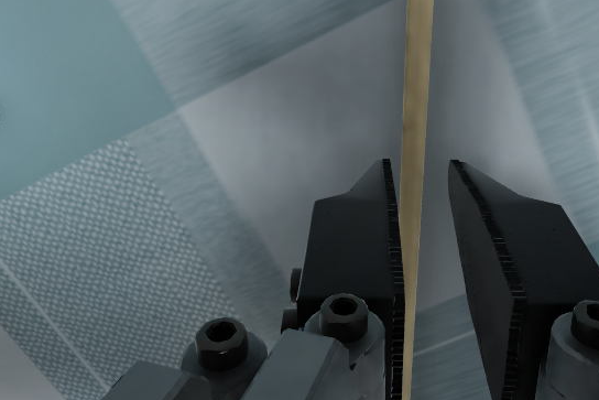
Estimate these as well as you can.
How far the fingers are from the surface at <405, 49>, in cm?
2.7cm

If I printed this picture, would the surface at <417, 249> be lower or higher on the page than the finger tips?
lower

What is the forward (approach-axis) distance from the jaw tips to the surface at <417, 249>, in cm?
0.5cm

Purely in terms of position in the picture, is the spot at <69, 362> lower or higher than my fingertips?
lower

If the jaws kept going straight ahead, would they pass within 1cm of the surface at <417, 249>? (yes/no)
no

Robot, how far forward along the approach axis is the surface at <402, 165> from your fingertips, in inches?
0.2in

